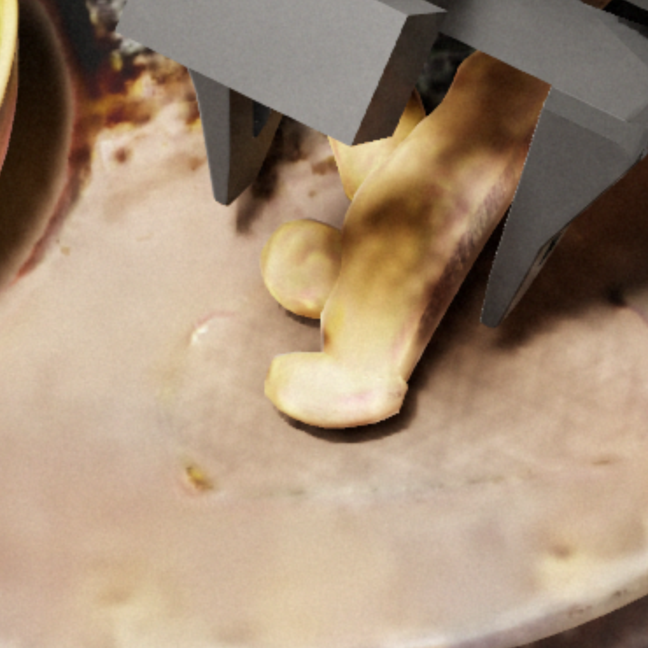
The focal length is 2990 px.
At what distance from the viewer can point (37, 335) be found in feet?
2.00

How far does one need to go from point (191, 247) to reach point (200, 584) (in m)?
0.07

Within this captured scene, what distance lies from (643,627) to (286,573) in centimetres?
8.0

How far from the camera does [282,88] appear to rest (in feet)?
1.50

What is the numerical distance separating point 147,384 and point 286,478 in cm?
3.5

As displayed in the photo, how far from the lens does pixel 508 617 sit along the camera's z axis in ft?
1.92

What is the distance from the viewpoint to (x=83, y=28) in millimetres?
635

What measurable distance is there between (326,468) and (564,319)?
58 millimetres

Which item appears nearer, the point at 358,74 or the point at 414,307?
the point at 358,74

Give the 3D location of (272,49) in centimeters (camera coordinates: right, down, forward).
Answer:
(-0.8, -4.2, 45.8)

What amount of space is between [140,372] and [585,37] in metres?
0.14

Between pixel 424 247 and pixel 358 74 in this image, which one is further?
pixel 424 247

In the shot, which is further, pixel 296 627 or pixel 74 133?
pixel 74 133

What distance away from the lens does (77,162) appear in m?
0.62

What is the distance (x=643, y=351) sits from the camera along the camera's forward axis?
0.60 m

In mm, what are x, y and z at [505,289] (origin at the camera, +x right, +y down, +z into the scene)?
(35, -7, 574)

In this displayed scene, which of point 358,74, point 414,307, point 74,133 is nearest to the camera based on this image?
point 358,74

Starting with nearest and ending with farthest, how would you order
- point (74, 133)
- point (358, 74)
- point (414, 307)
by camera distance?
point (358, 74) < point (414, 307) < point (74, 133)

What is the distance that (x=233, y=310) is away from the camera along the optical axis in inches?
24.04

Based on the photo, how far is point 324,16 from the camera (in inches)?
17.93

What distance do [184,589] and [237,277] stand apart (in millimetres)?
67

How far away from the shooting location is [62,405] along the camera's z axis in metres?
0.60

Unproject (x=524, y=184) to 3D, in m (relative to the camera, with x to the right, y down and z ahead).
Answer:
(0.037, -0.025, 0.545)
